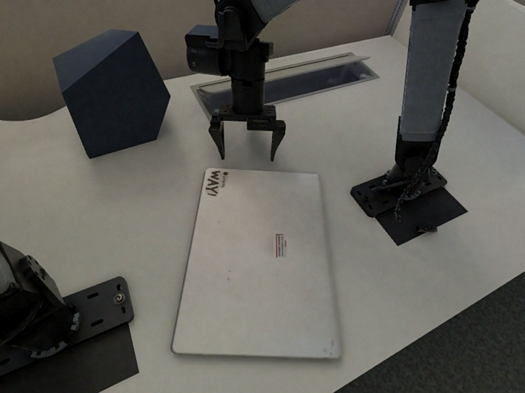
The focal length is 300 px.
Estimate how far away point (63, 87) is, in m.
0.467
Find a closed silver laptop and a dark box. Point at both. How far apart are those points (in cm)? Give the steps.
Closed silver laptop: pixel (266, 247), depth ~ 48.0 cm
Dark box: pixel (93, 89), depth ~ 48.4 cm
Offset in the image plane ~ 38.2 cm
Depth offset = 48.4 - 48.0 = 0.4 cm
Straight-line distance = sqrt(offset in the image plane**2 + depth offset**2) = sqrt(38.2**2 + 0.4**2) = 38.2 cm
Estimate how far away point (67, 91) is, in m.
0.467
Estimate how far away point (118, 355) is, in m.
0.389
